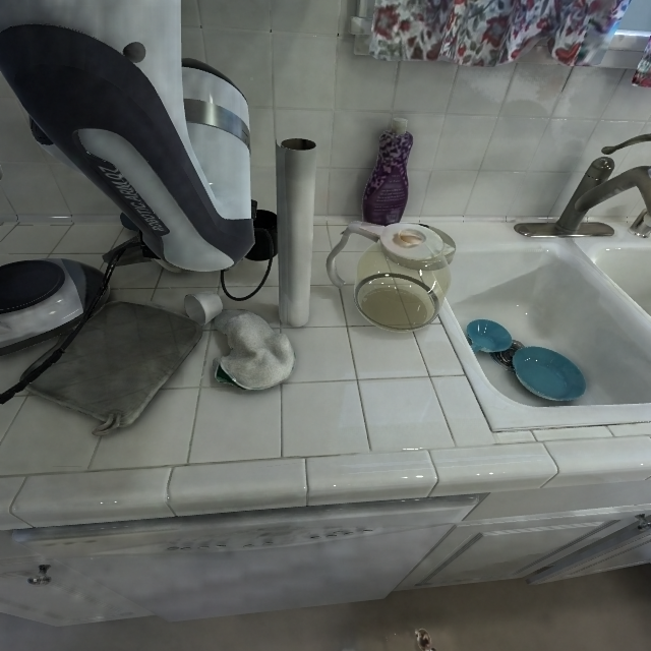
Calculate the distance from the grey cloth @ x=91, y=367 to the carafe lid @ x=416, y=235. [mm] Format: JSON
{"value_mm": 510}

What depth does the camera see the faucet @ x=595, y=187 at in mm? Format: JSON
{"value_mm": 765}

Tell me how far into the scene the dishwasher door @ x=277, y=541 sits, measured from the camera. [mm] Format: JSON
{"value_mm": 510}

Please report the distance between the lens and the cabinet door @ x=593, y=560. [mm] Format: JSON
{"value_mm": 865}

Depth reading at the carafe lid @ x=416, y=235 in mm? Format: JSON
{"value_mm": 556}

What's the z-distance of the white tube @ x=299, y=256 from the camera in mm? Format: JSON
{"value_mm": 505}

